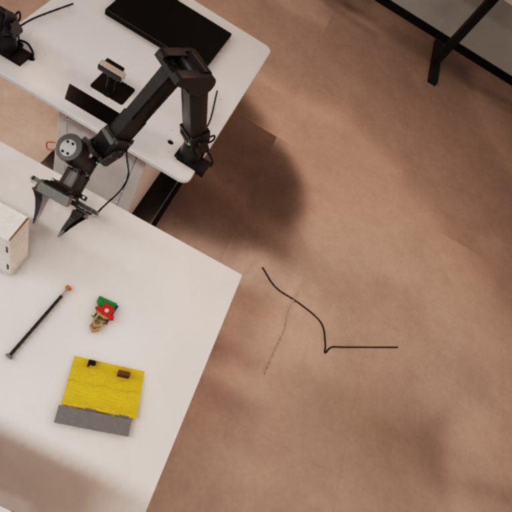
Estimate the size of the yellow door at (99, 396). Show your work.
True span ≈ 15.5 cm
Edge pixels: (65, 389), (138, 405)
Apparent span = √((138 − 65)² + (405 − 389)²) = 75 px
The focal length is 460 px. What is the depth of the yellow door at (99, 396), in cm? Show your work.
Depth = focal length × true span ÷ apparent span = 460 × 15.5 ÷ 75 = 95.1 cm
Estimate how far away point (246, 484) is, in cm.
171.7
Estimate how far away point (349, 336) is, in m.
2.192
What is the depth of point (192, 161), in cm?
132.6
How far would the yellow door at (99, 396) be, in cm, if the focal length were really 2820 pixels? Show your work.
Depth = focal length × true span ÷ apparent span = 2820 × 15.5 ÷ 75 = 582.8 cm
